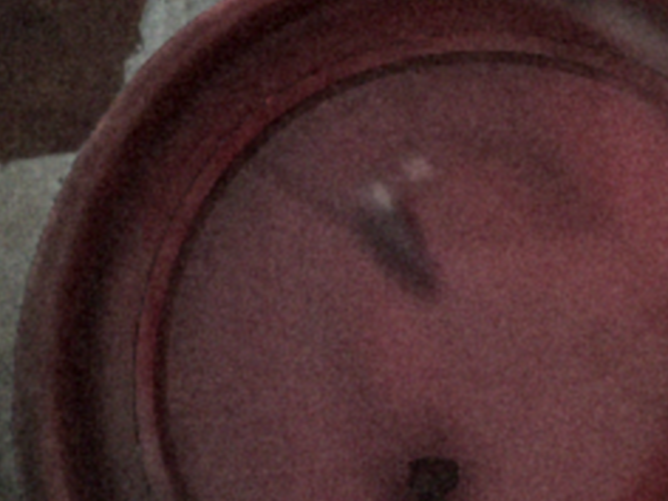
**Could you estimate how far the surface at (222, 284) is from the camera?**
144 mm.

**distance from the surface at (174, 43) to the surface at (556, 428)?**
90 mm.

**How far from the camera would you say the surface at (120, 409) is?**
143 mm.

**Please report the distance between the lens and the surface at (134, 120).**
137 mm.

**Between the surface at (120, 409) and the surface at (43, 437), what's the distance?**
12 mm.

**Tell me the distance from the viewpoint to the surface at (556, 428).**
137 mm.

**Estimate depth: the surface at (174, 43).**
136 mm.

